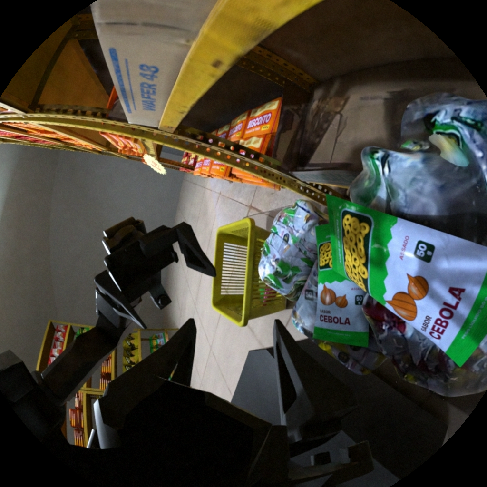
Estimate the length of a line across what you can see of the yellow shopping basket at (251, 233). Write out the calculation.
True size ~ 36.7 cm
Edge pixels: (230, 223), (253, 319)
Apparent size = sqrt((253 - 230)**2 + (319 - 223)**2) = 99 px
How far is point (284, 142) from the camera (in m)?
0.430
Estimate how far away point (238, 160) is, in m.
0.607
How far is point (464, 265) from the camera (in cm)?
7.2
